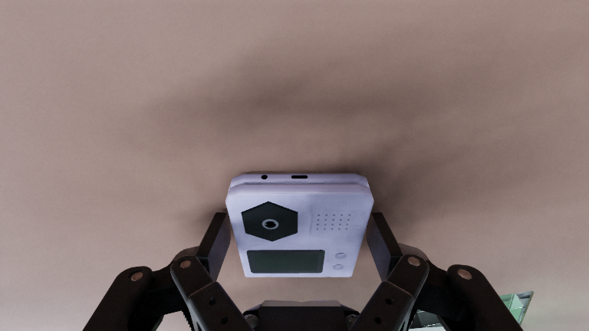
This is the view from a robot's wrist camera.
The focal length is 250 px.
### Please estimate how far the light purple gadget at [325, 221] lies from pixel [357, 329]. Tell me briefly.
Approximately 5.9 centimeters.

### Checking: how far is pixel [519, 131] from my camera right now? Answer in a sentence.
The camera is 11.8 centimeters from pixel [519, 131].

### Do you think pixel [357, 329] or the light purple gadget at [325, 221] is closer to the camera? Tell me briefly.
Pixel [357, 329], it seems.

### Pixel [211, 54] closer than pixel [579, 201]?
yes

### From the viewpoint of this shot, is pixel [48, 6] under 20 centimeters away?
yes

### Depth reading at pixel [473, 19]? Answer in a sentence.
I'd estimate 8.8 centimeters.

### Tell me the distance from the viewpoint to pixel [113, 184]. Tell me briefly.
Maybe 13.9 centimeters.

